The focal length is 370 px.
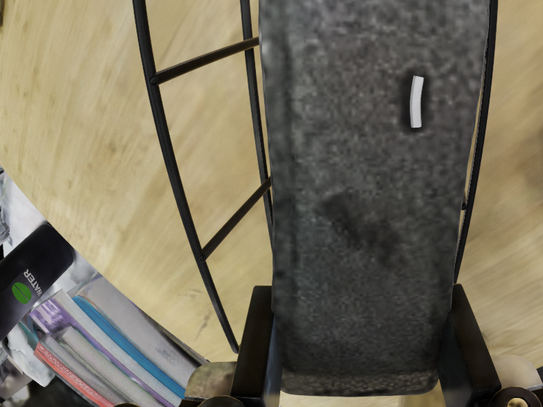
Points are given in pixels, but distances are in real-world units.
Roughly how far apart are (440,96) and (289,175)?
0.117 ft

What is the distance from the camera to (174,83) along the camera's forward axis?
0.23 metres

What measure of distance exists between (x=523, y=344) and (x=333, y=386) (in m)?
0.25

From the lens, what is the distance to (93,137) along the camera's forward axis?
0.29 meters

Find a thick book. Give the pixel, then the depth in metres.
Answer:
(132, 394), 0.511 metres

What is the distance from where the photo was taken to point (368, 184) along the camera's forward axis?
0.08 metres

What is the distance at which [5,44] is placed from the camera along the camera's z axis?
27.9 centimetres

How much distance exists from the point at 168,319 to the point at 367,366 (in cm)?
35.6

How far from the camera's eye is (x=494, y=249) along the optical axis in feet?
0.69

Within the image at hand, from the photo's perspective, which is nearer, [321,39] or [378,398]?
[321,39]

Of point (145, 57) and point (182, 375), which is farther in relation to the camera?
point (182, 375)

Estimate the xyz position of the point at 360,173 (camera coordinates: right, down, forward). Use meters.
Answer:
(0.019, -0.006, 0.076)

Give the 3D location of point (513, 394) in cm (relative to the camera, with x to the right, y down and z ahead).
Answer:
(4.7, 4.0, 5.8)

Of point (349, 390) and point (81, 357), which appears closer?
point (349, 390)

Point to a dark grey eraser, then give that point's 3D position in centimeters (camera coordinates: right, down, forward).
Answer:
(396, 135), at (2.5, -1.4, 7.2)

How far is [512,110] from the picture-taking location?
0.16 m

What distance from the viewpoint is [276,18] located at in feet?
0.22

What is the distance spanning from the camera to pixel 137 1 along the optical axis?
89mm

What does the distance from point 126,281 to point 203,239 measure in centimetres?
15.5

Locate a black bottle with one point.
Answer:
(30,258)
